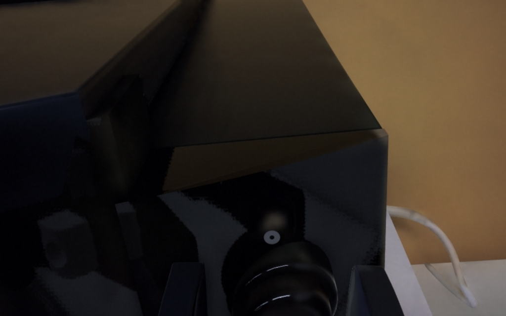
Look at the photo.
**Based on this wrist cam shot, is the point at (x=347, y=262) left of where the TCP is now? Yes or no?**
No.

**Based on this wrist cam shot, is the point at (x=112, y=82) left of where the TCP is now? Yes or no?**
Yes.

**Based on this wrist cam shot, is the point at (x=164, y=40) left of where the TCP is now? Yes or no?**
Yes.

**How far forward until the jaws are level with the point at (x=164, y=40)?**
9.4 cm.

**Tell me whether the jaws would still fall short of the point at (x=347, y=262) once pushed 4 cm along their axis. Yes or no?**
No.

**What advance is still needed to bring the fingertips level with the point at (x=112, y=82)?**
2.2 cm.

